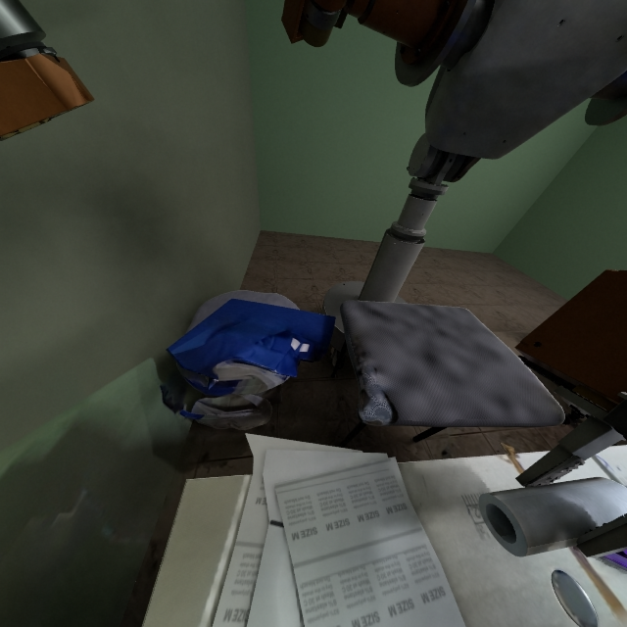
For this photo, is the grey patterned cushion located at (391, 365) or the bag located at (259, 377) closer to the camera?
grey patterned cushion
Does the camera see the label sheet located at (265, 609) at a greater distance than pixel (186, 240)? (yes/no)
No
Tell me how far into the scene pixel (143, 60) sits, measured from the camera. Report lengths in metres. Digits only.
0.495
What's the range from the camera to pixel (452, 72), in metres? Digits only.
0.379
